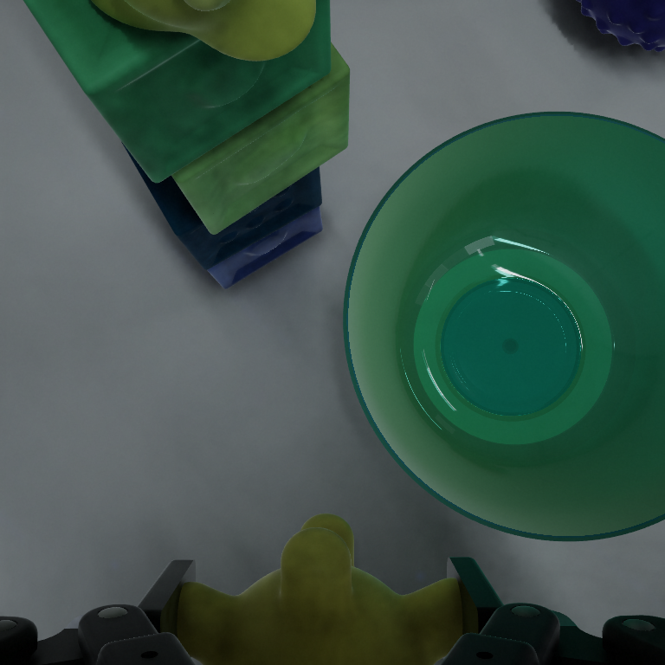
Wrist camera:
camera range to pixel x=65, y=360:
0.35m.
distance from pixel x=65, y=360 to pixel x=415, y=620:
0.24m.
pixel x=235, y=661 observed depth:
0.15m.
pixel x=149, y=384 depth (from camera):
0.34m.
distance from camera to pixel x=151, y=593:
0.15m.
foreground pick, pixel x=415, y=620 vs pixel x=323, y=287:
Pixel x=415, y=620.
